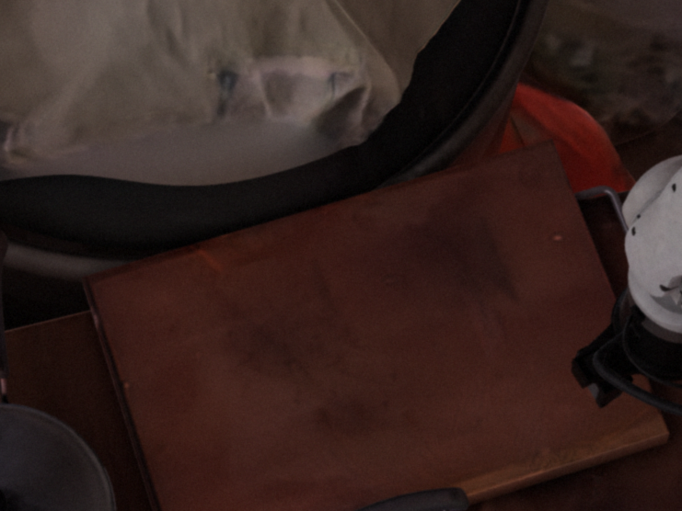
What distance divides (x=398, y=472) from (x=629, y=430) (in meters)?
0.183

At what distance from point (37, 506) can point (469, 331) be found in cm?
37.1

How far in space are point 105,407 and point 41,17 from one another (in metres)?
0.309

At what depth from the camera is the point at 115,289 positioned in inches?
79.38

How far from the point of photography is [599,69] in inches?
113.72

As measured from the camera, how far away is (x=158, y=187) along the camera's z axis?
200.9cm

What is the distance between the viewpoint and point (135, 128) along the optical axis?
1.935 meters

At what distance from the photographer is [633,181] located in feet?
8.800

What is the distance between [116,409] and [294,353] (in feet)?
0.480

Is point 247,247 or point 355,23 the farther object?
point 247,247

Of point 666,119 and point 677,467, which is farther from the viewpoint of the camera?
point 666,119

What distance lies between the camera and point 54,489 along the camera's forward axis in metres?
1.872

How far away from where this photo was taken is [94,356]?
2.020m

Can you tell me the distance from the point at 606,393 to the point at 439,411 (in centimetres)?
19.1

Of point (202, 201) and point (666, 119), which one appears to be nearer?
point (202, 201)

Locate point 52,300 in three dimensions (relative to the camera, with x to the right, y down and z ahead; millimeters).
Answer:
(-242, 38, 2146)

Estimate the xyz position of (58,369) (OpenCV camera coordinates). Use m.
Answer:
(-0.223, 0.090, 2.015)

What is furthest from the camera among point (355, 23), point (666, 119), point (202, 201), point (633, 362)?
point (666, 119)

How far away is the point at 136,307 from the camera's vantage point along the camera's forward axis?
201.0cm

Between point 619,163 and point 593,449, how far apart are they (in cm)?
77.0

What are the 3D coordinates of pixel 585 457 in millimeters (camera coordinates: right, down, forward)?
(188, 155, 1955)

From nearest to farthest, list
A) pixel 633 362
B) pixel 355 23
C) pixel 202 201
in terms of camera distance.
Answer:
pixel 633 362 → pixel 355 23 → pixel 202 201

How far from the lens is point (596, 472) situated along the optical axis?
1.975 meters
